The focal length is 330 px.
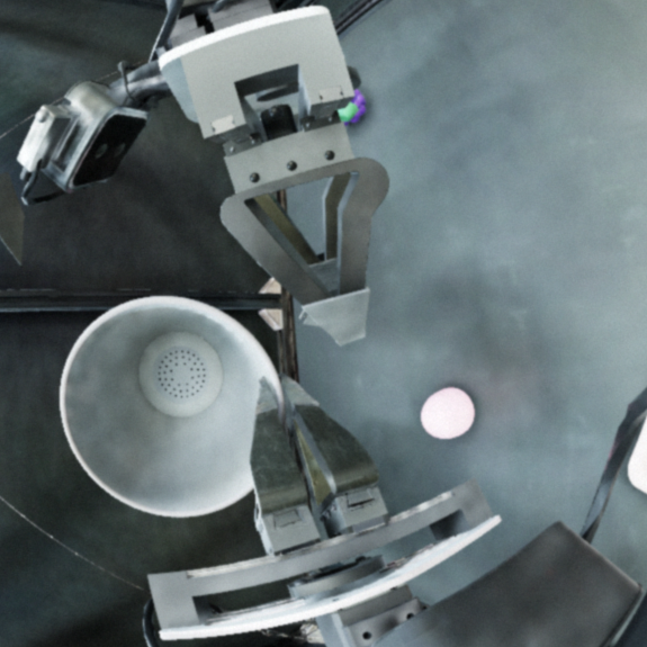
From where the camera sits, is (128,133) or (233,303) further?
(233,303)

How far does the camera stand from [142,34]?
355 mm

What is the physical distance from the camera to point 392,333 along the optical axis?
0.33 metres

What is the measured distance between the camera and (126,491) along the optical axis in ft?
0.48

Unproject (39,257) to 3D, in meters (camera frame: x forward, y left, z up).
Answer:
(0.280, 0.338, 0.081)

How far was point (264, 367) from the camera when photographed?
168 millimetres

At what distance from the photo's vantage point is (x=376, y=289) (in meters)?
0.34

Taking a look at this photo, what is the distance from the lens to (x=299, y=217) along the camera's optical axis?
17.87 inches

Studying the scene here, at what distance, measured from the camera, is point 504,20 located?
0.19 m

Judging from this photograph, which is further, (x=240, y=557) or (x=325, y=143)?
(x=240, y=557)

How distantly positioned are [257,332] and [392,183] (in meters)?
0.27

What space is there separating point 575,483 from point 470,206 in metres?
0.25

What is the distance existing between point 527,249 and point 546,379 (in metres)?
0.10

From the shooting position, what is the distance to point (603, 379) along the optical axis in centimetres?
17.1

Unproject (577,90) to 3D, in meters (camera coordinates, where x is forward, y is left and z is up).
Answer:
(0.160, -0.209, 0.193)

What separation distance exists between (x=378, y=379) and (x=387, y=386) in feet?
0.05
